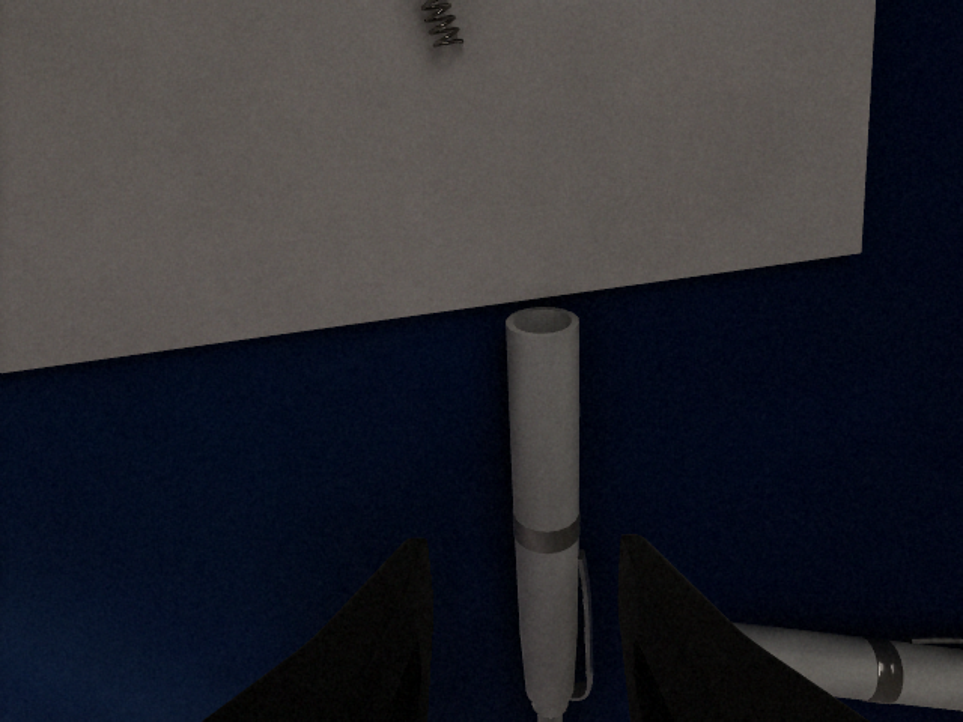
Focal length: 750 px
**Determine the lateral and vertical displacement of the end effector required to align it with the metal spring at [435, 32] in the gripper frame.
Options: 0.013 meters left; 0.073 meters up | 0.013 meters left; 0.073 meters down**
0.013 meters left; 0.073 meters up

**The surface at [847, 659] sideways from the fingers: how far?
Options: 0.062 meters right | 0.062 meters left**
0.062 meters right

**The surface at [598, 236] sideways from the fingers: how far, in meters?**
0.010 meters right

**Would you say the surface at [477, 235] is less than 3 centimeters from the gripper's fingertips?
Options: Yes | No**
No

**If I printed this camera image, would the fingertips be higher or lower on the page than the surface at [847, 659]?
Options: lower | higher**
higher

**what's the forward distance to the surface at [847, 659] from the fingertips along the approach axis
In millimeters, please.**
17 millimeters

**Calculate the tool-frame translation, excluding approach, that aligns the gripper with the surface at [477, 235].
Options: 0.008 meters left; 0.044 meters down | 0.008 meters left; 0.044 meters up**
0.008 meters left; 0.044 meters up

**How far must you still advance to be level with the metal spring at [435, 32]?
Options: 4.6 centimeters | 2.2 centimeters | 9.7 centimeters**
2.2 centimeters

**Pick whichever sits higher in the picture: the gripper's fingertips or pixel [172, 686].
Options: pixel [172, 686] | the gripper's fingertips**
the gripper's fingertips

